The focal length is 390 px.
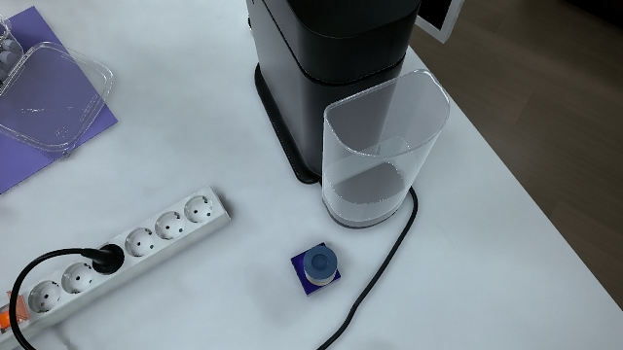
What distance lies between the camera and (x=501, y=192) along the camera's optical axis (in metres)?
0.568

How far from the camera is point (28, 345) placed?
0.445 metres

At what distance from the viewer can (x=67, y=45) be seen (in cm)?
69.2

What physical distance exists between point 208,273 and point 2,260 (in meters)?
0.287

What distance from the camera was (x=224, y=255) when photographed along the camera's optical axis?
539mm

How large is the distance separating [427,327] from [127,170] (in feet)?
1.568

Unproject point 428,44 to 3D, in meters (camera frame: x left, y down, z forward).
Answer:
(-0.481, -0.536, 1.616)

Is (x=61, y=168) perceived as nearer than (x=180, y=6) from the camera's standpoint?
Yes

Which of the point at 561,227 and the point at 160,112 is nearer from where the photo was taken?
the point at 160,112

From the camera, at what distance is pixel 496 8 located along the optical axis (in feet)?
5.537

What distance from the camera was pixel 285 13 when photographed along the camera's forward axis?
34.7cm

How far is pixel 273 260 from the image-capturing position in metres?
0.535

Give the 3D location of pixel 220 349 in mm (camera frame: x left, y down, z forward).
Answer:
(113, 218, 492)

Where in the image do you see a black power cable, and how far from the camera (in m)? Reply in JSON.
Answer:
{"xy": [61, 252], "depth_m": 0.436}

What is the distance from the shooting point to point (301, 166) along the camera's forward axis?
57.9 cm

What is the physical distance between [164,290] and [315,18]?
1.305 feet

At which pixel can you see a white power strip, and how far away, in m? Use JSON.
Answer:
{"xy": [143, 239], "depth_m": 0.526}

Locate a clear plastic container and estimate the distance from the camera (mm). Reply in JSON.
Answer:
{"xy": [41, 93], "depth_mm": 619}

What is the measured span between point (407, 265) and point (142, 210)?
380 mm

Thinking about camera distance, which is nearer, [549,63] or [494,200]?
[494,200]
